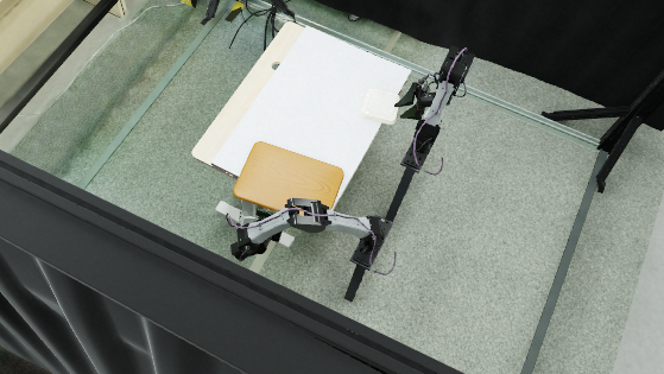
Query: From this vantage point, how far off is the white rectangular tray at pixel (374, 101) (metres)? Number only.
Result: 2.49
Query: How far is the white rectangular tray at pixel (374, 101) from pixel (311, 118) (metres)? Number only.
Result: 0.27
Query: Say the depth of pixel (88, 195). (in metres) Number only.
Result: 0.82
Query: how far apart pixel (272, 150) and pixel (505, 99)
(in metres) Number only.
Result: 1.65
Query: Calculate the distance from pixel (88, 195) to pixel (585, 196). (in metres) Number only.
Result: 2.85
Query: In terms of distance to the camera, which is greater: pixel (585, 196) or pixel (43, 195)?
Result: pixel (585, 196)
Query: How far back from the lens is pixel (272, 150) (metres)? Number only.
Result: 2.34
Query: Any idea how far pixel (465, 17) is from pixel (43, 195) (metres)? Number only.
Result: 2.86
